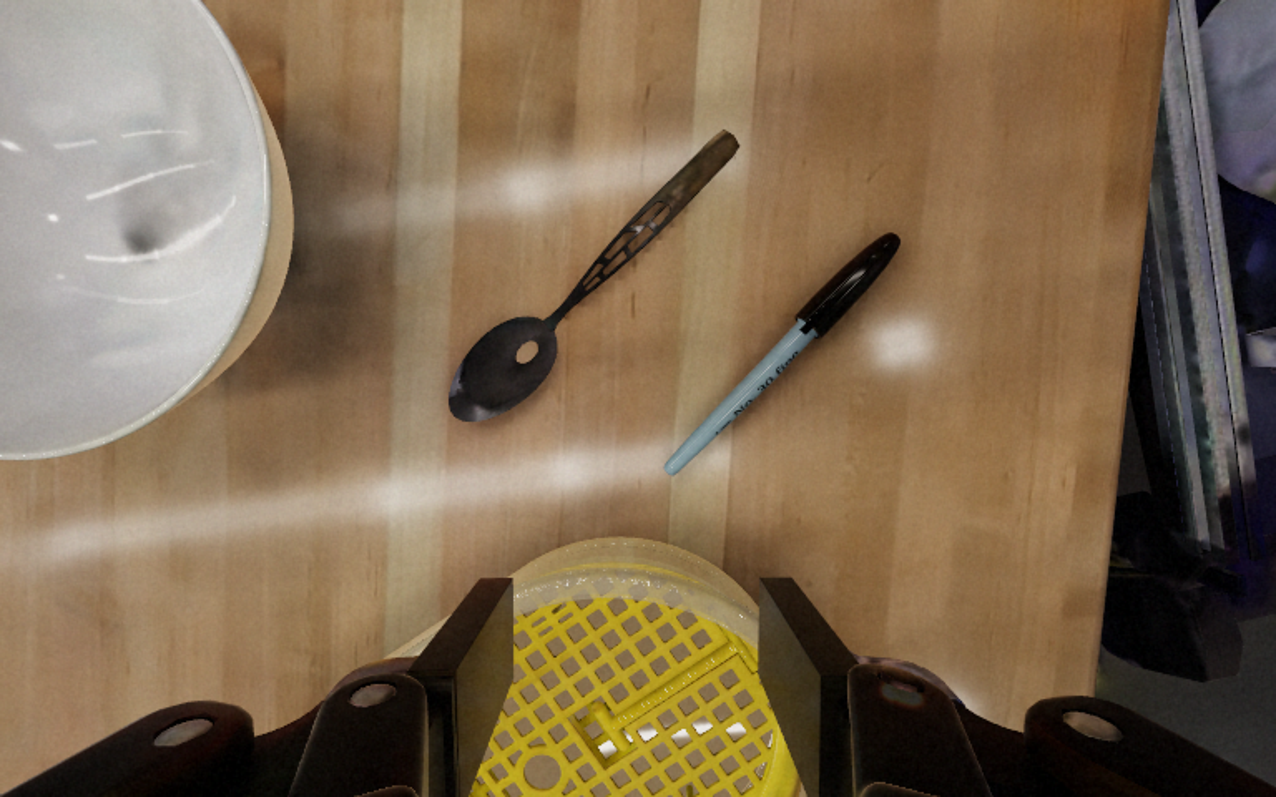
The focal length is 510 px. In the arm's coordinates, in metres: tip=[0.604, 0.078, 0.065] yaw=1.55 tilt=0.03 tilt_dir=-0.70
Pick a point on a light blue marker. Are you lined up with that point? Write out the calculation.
Light blue marker: at (741, 394)
Spot straight below the gripper: (641, 484)
Gap right in the image: about 0.043 m
Gap up in the image: about 0.043 m
Image right, in the arm's axes = (cos(yaw), sin(yaw)) = (cos(1.55), sin(1.55)) = (0.021, 1.000)
Image up, in the arm's axes = (-sin(yaw), cos(yaw)) = (-1.000, 0.021)
Move = gap right * image right + gap up * image up = 0.043 * (0.021, 1.000) + 0.043 * (-1.000, 0.021) = (-0.042, 0.044) m
Target = tip + move = (0.604, 0.078) + (-0.042, 0.044) = (0.562, 0.122) m
Length of the move = sqrt((-0.042)^2 + 0.044^2) = 0.061 m
Lined up (within 0.02 m)? 0.061 >= 0.02, so no
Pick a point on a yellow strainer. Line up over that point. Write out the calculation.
Yellow strainer: at (740, 656)
Spot straight below the gripper: (641, 484)
Gap right in the image: about 0.043 m
Gap up in the image: about -0.071 m
Image right, in the arm's axes = (cos(yaw), sin(yaw)) = (cos(1.55), sin(1.55)) = (0.021, 1.000)
Image up, in the arm's axes = (-sin(yaw), cos(yaw)) = (-1.000, 0.021)
Move = gap right * image right + gap up * image up = 0.043 * (0.021, 1.000) + (-0.071) * (-1.000, 0.021) = (0.072, 0.042) m
Target = tip + move = (0.604, 0.078) + (0.072, 0.042) = (0.676, 0.120) m
Length of the move = sqrt(0.072^2 + 0.042^2) = 0.083 m
Lined up to begin with (within 0.02 m)? 0.083 >= 0.02, so no
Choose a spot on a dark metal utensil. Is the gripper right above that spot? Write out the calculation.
Dark metal utensil: at (492, 377)
Spot straight below the gripper: (641, 484)
Gap right in the image: about -0.068 m
Gap up in the image: about 0.050 m
Image right, in the arm's axes = (cos(yaw), sin(yaw)) = (cos(1.55), sin(1.55)) = (0.021, 1.000)
Image up, in the arm's axes = (-sin(yaw), cos(yaw)) = (-1.000, 0.021)
Move = gap right * image right + gap up * image up = -0.068 * (0.021, 1.000) + 0.050 * (-1.000, 0.021) = (-0.051, -0.067) m
Target = tip + move = (0.604, 0.078) + (-0.051, -0.067) = (0.553, 0.011) m
Length of the move = sqrt((-0.051)^2 + (-0.067)^2) = 0.084 m
Lined up (within 0.02 m)? 0.084 >= 0.02, so no
